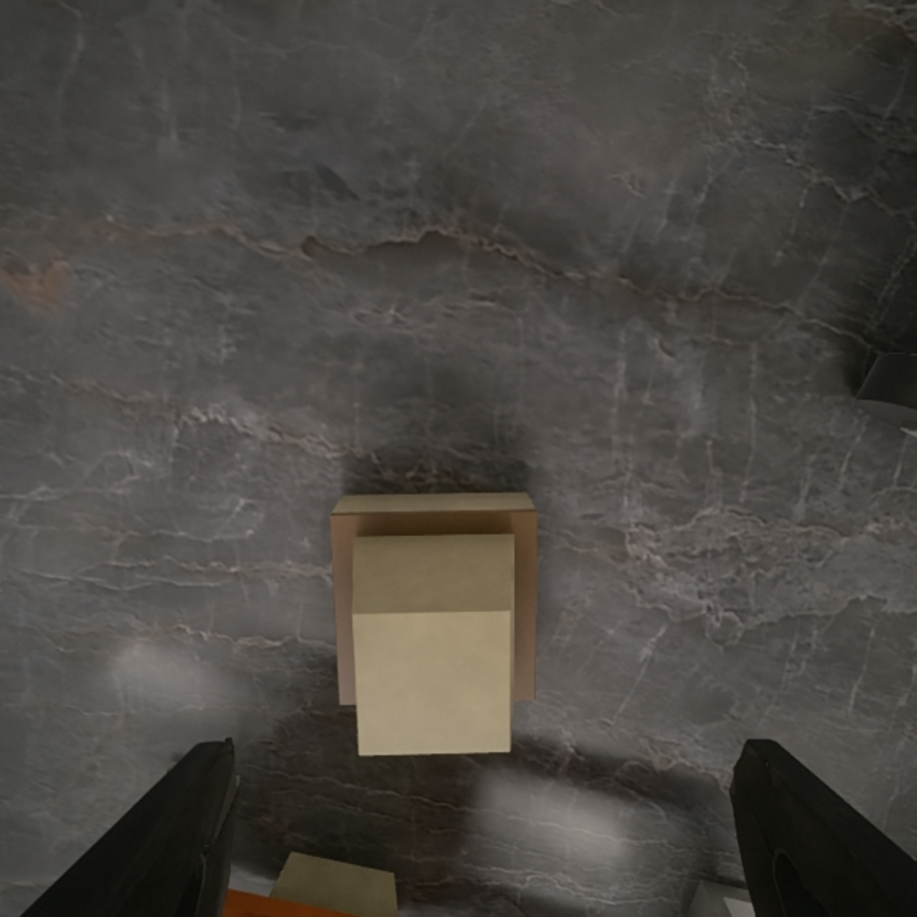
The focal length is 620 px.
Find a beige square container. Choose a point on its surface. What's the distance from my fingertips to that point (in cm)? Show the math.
Where the fingertips would meet: at (487, 783), depth ≈ 9.7 cm
Beige square container: at (411, 575), depth ≈ 13.1 cm
Forward = object depth - fingertip depth = 13.1 - 9.7 = 3.4 cm
Right of the fingertips ≈ -1.4 cm
Down from the fingertips ≈ -2.6 cm
Distance = sqrt(forward^2 + right^2 + down^2) = sqrt(3.4^2 + (-1.4)^2 + (-2.6)^2) = 4.5 cm
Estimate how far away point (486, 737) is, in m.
0.122
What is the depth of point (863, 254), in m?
0.159
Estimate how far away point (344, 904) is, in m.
0.163
